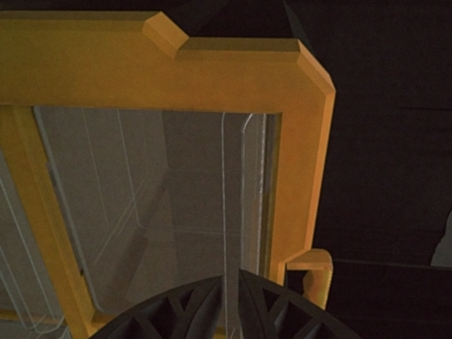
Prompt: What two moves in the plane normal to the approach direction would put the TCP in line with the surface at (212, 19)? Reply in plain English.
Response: Move 0.8cm left and 9.8cm up to align with the surface at (212, 19).

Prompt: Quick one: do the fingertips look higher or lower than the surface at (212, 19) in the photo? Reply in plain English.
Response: In the photo, the fingertips appear lower than the surface at (212, 19).

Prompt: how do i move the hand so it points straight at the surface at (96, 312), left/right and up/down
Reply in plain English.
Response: Translate 6.8cm left and 4.1cm down.

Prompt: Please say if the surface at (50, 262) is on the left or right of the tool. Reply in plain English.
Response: My answer: left.

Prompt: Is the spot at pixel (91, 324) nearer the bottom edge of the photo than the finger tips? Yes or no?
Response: Yes.

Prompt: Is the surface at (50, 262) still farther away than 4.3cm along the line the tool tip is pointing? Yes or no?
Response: no

